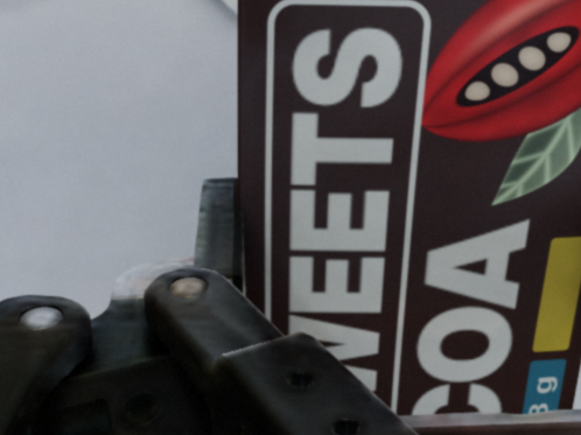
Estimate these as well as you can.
distance camera point 328,71
(Unit: metres) Round it. Tell me briefly.
0.14 m, roughly.

distance camera point 124,357
(Unit: metres) Round it. Tell me briefly.
0.12 m, roughly.

distance camera point 439,299
(Unit: metres) Round it. Tell me briefly.
0.16 m, roughly.

distance camera point 112,243
(Unit: metres) Round it. Tell me briefly.
0.31 m, roughly.

distance camera point 531,321
(Unit: metres) Round it. Tell me briefly.
0.16 m, roughly.

distance camera point 302,96
(Unit: metres) Round it. Tell me briefly.
0.14 m, roughly.

